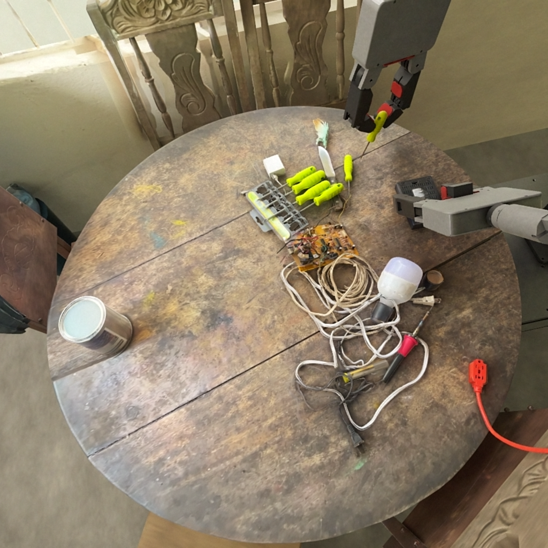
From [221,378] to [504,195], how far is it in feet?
2.245

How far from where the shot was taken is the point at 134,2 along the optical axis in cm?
103.0

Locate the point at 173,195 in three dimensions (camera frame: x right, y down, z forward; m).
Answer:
(-0.292, -0.230, 1.060)

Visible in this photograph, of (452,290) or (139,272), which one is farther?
(139,272)

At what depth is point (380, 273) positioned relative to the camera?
34.92 inches

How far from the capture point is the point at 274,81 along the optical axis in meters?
1.318

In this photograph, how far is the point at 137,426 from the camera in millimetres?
793

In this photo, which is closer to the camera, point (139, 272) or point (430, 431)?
point (430, 431)

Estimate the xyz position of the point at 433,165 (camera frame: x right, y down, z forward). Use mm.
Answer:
(439, -300, 1005)

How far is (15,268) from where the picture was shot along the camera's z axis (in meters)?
1.055

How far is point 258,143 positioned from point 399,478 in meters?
0.939

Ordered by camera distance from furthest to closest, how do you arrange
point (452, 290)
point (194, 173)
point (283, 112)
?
point (283, 112) > point (194, 173) > point (452, 290)

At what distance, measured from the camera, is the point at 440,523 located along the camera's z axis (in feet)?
2.434

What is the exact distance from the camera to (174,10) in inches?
41.92

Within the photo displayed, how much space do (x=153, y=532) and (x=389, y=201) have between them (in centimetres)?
108.8

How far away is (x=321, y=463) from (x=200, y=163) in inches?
34.10

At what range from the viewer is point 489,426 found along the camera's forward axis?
0.709 m
